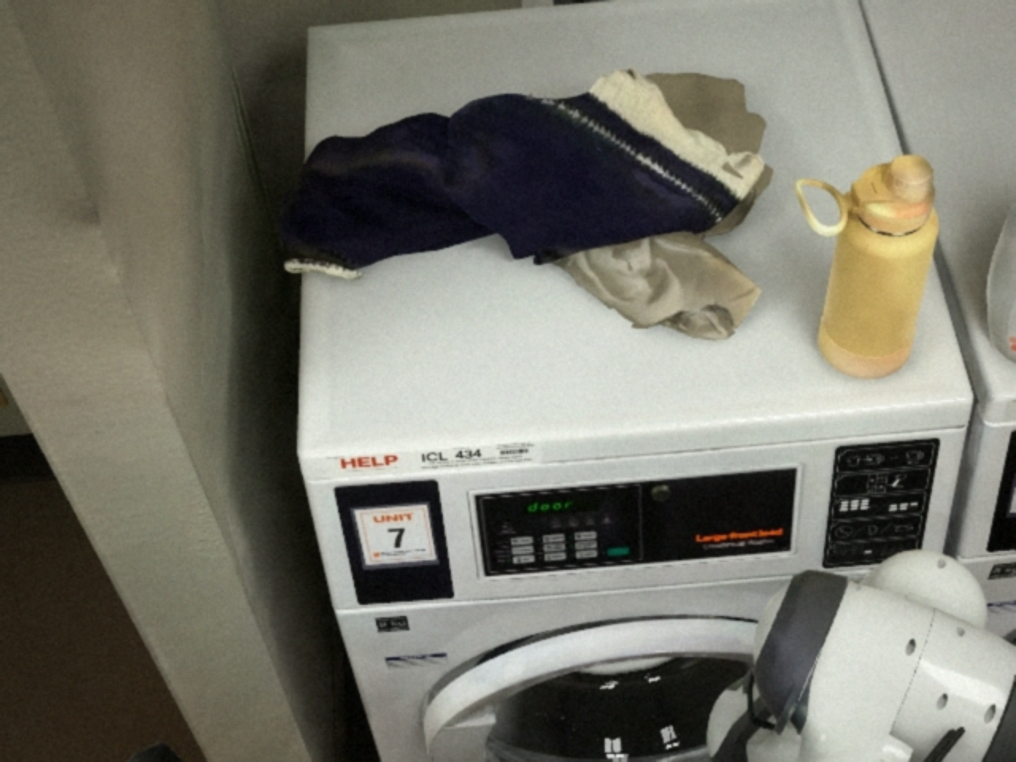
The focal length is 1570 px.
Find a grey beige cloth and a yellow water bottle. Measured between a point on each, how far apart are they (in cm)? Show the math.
Grey beige cloth: pixel (689, 286), depth ≈ 163.6 cm
Yellow water bottle: pixel (869, 334), depth ≈ 153.4 cm
Gap in the image plane ≈ 17.2 cm
Depth gap = 163.6 − 153.4 = 10.2 cm
Straight-line distance = √(gap in the image plane² + depth gap²) = √(17.2² + 10.2²) = 20.0 cm
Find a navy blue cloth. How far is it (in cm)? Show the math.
Position in the image: (453, 183)
Edge pixels: (278, 227), (715, 140)
Span in pixels = √((715 − 278)² + (227 − 140)²) = 446 px
True span ≈ 48.7 cm
Distance from the camera = focal length × true span / span in pixels = 1570 × 48.7 / 446 = 171.4 cm
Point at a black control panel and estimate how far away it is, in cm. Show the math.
Position in the image: (724, 526)
Edge pixels: (479, 535), (792, 509)
Span in pixels = √((792 − 479)² + (535 − 509)²) = 314 px
True span ≈ 33.4 cm
Distance from the camera = focal length × true span / span in pixels = 1570 × 33.4 / 314 = 167.0 cm
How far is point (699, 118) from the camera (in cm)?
175.5
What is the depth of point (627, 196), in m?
1.63
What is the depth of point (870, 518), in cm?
168.2
